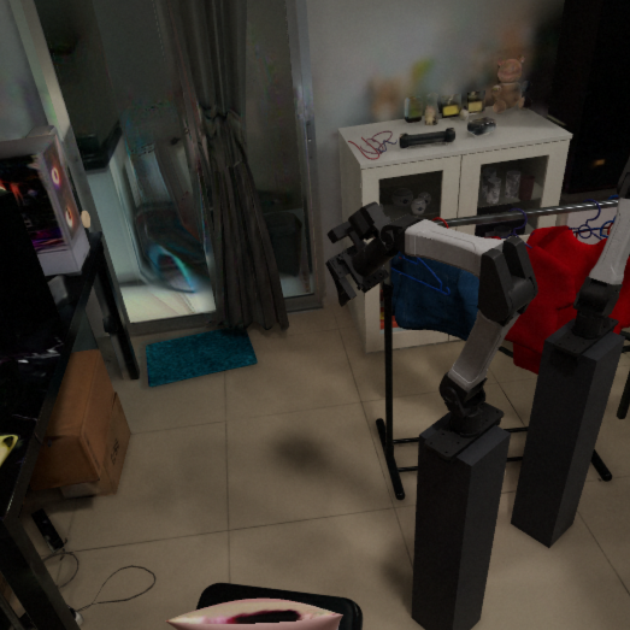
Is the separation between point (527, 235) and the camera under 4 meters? yes
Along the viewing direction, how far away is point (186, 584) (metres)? roughly 1.90 meters
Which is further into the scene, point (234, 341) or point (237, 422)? point (234, 341)
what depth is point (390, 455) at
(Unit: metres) roughly 2.29 meters
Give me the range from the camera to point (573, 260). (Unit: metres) roughly 1.95 meters
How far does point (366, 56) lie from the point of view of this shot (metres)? roughly 2.73 meters
